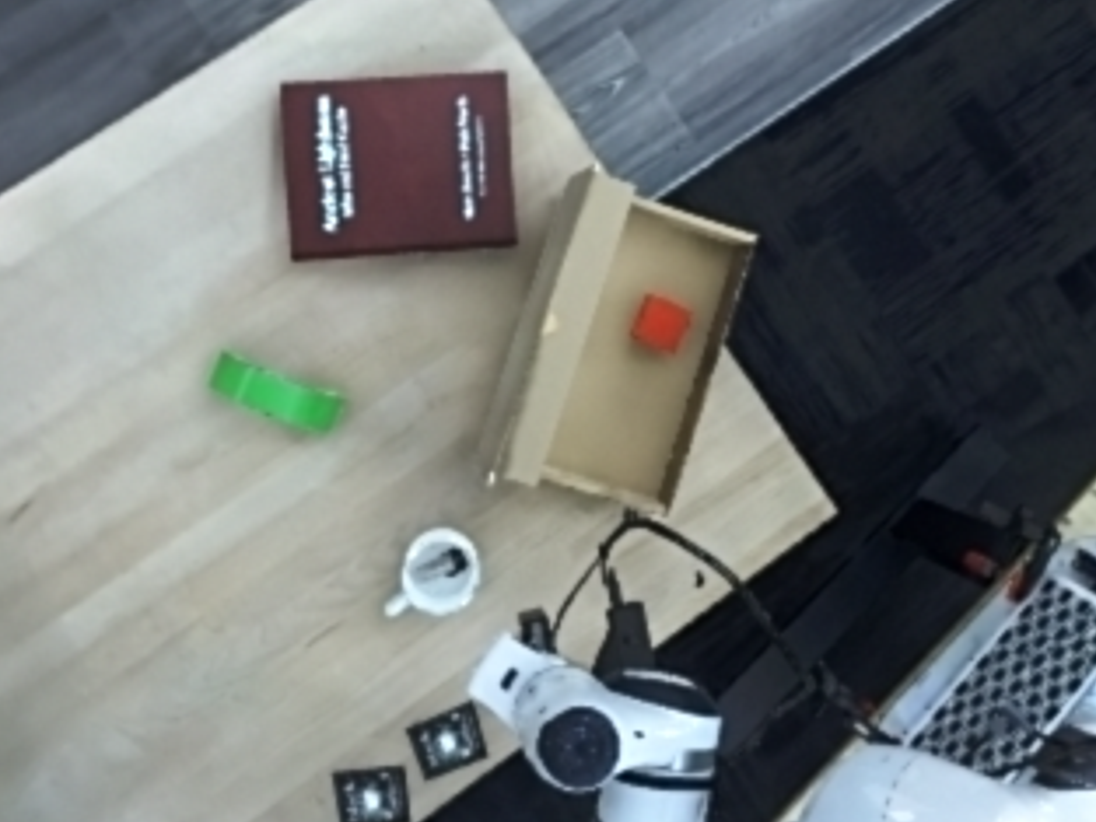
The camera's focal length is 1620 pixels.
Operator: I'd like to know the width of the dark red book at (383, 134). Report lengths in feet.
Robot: 0.8
